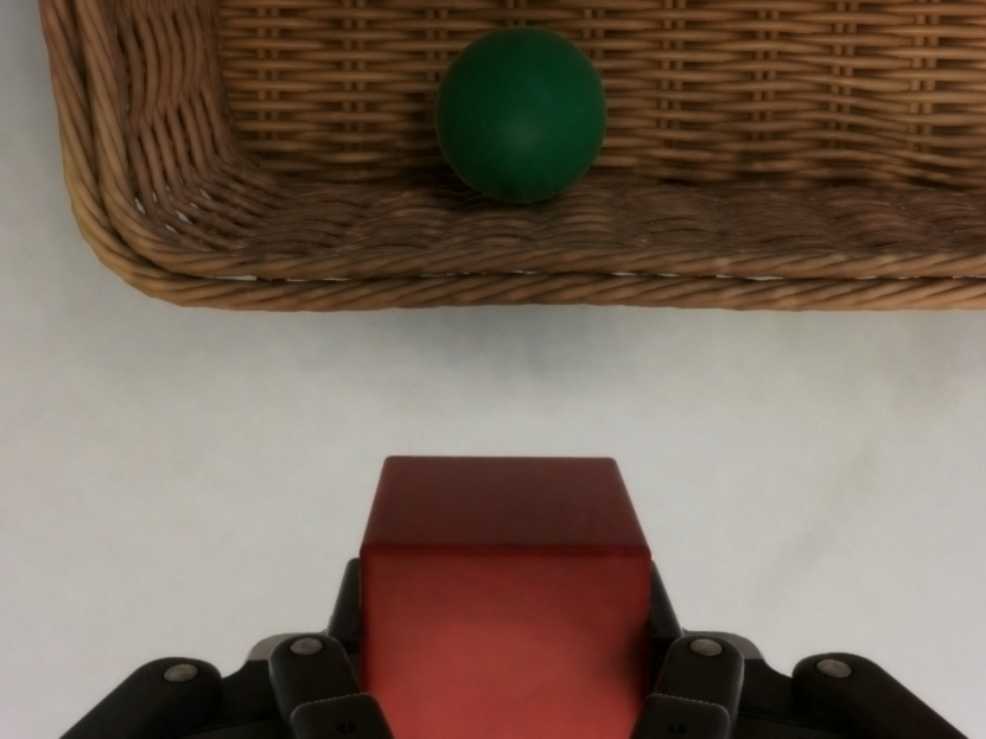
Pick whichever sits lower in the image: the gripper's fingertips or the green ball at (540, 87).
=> The gripper's fingertips
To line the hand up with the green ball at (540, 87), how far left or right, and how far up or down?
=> Right 1.0 cm / up 10.1 cm
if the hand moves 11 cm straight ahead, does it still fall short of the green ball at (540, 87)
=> No
